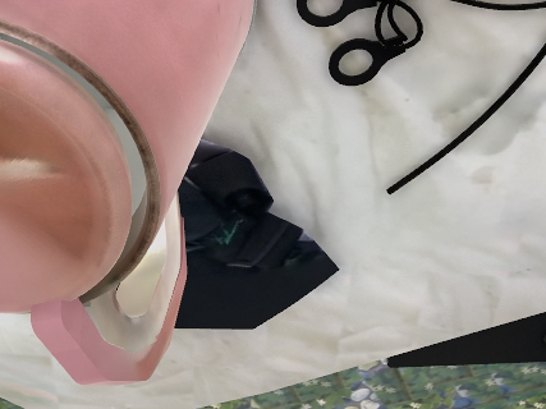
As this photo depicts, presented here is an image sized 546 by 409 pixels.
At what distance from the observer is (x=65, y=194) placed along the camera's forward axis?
0.239 meters

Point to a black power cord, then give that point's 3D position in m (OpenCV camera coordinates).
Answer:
(503,100), at (0.158, -0.071, 0.474)

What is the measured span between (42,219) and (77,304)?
1.69 inches

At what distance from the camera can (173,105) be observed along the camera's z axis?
263 mm

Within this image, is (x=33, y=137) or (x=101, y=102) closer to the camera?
(x=33, y=137)

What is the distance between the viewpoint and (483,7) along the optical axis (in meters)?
0.438

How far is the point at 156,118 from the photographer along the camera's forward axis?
246 millimetres

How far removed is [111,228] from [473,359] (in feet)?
3.067

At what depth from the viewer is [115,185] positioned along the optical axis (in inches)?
9.23

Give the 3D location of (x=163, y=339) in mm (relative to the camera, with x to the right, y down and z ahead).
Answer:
(-54, 67, 346)

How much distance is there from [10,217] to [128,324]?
8.6 centimetres

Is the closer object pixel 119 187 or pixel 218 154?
pixel 119 187

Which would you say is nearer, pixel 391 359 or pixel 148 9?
pixel 148 9

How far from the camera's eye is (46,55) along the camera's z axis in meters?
0.440

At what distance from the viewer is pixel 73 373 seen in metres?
0.277

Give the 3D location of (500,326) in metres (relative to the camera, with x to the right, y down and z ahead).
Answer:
(0.339, 0.182, 1.029)

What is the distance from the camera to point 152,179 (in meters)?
0.244

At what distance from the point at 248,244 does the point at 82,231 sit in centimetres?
26.2
